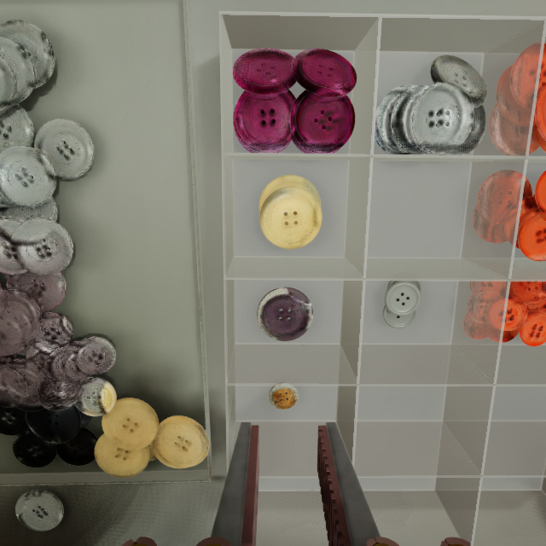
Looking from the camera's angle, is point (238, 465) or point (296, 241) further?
point (296, 241)

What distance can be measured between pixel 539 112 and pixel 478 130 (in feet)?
0.080

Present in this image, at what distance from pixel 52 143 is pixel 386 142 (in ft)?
0.500

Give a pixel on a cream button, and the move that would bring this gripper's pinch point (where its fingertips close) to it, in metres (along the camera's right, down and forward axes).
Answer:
(279, 203), offset (-0.003, -0.102, 0.033)

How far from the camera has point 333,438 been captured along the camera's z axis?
0.156m

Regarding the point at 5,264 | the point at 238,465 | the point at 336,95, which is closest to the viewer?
the point at 238,465

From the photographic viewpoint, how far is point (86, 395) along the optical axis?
0.705ft

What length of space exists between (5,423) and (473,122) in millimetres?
276

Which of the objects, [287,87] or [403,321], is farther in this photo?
[403,321]

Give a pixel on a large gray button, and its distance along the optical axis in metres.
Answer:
[55,136], 0.196 metres

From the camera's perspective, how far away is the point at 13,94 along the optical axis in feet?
0.595

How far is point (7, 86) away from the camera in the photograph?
7.09 inches

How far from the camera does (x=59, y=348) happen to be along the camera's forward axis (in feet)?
0.683

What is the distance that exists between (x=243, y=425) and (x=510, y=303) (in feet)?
0.457

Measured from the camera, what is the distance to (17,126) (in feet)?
0.636

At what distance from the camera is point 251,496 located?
5.09 inches

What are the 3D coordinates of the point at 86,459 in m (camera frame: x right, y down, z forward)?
(-0.103, 0.103, 0.235)

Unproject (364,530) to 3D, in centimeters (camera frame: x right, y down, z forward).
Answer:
(2.5, 7.0, 11.6)

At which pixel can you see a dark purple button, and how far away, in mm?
(265, 313), 217 mm

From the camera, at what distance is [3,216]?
199 mm
